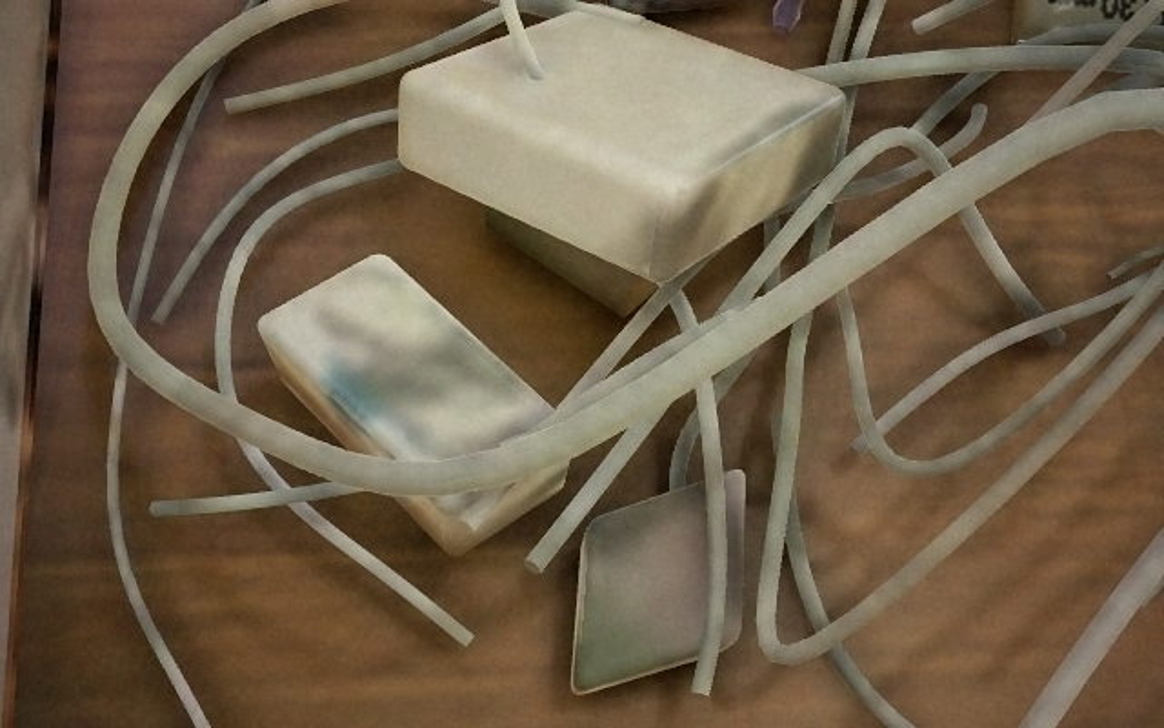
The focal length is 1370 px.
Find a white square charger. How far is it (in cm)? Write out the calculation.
Pixel: (679, 117)
Edges: (400, 84), (769, 216)
Apparent span = sqrt((769 - 400)**2 + (216 - 84)**2) = 392 px
Physical span ~ 8.0 cm
Distance = focal length * physical span / apparent span = 1370 * 8.0 / 392 = 28.0 cm
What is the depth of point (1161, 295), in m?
0.330
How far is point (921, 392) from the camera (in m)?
0.300
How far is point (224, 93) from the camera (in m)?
0.332
